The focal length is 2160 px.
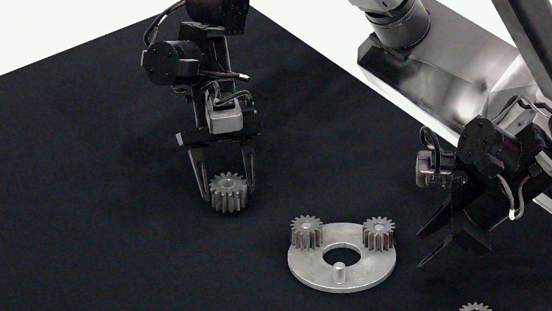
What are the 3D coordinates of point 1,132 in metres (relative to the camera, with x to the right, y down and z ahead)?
(-0.381, -0.031, 2.994)

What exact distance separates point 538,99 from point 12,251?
74.6 cm

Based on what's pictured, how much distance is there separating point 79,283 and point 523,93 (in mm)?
731

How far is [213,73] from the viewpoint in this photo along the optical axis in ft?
9.102

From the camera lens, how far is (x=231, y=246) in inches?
108.98

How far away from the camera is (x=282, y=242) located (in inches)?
109.12

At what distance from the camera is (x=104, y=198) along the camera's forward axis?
2.861 metres

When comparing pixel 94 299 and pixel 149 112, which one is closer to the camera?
pixel 94 299

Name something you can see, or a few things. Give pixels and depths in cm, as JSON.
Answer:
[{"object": "round plate", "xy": [359, 274], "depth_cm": 269.9}, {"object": "larger silver gear", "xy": [232, 189], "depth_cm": 280.8}]

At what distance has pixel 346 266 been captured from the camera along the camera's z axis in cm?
272.7

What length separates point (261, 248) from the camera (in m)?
2.762

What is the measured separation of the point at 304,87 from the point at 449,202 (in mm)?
482

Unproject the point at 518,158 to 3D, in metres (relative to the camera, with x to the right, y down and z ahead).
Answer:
(0.283, 0.003, 2.522)

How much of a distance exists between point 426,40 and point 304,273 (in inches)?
22.98

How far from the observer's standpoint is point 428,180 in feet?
8.341

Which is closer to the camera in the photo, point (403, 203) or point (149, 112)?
point (403, 203)

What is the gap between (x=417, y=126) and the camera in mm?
2980
